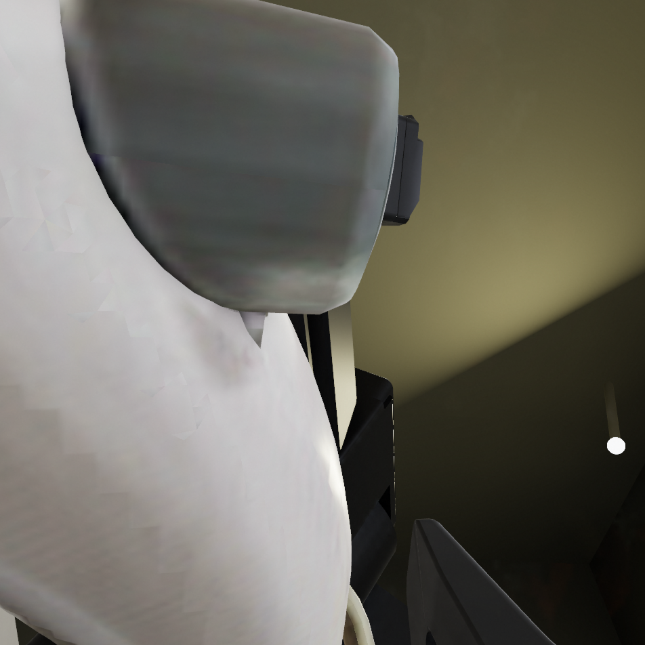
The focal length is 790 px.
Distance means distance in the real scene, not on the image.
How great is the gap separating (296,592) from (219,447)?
0.057 feet

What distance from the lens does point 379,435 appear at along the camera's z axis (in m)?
0.456

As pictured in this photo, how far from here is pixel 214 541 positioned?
50 millimetres

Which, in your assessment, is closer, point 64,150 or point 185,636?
point 64,150

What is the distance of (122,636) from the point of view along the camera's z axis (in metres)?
0.054

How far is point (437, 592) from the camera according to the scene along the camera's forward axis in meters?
0.092

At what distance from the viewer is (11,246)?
34 millimetres

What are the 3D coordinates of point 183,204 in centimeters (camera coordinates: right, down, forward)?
(-0.7, -0.6, 3.8)

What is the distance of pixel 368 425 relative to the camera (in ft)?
1.437

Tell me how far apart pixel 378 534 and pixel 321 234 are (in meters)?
0.484

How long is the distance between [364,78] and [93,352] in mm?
19

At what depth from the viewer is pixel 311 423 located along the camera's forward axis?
0.055m

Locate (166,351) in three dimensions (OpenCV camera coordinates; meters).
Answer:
(-0.008, 0.002, 0.041)

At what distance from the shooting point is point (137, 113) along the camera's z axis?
1.42 inches

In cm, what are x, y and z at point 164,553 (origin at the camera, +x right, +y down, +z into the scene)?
(-1.0, 1.5, 4.9)

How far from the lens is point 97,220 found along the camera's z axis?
37mm
